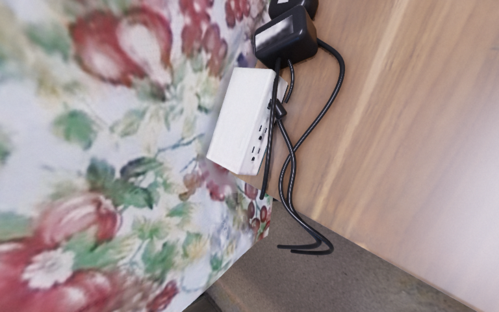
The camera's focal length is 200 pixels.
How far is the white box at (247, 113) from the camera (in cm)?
25.6
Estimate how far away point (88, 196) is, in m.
0.206
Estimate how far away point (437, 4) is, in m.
0.197
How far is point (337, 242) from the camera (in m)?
1.017
